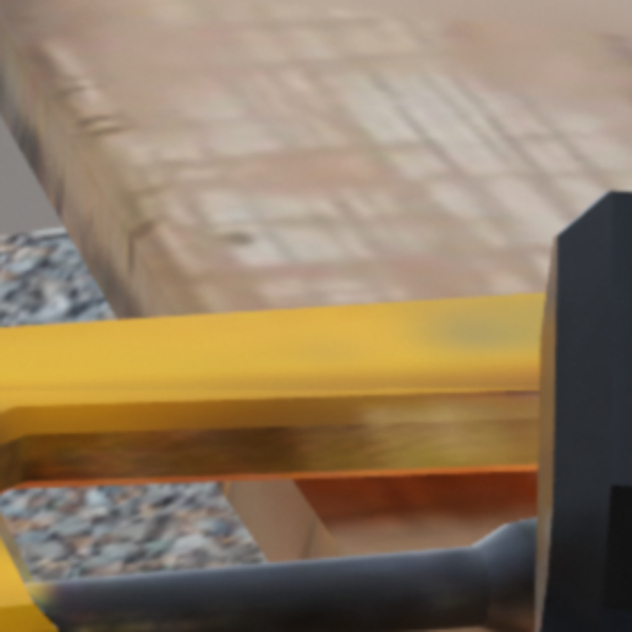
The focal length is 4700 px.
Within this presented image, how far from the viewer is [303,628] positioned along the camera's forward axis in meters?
0.67

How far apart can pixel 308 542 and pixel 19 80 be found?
8.21 inches

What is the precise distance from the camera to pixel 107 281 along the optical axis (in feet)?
2.82

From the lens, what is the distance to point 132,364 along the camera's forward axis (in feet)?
2.40

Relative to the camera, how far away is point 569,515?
488 mm

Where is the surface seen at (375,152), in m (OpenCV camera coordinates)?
(0.011, -0.031, 0.879)

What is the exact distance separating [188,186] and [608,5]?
133 mm

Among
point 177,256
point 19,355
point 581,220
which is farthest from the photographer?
point 177,256

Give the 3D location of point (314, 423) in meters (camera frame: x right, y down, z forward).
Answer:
(0.000, 0.016, 0.722)

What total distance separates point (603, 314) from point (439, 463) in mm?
228

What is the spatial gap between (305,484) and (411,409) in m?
0.03

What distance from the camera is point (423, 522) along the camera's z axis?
2.403 feet

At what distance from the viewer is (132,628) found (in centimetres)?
66.1

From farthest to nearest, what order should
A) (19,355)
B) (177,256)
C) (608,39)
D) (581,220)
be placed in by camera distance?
1. (608,39)
2. (177,256)
3. (19,355)
4. (581,220)

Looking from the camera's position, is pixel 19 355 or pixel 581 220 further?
pixel 19 355

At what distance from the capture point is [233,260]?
2.723 ft

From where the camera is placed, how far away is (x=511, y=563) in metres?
0.68

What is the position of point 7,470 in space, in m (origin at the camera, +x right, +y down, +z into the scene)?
(-0.047, 0.023, 0.712)

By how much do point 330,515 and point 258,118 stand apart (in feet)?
0.57

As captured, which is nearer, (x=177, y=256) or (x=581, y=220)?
(x=581, y=220)

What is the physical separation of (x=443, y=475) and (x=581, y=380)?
0.827 ft

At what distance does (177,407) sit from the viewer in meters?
0.72

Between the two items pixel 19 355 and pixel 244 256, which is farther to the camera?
pixel 244 256
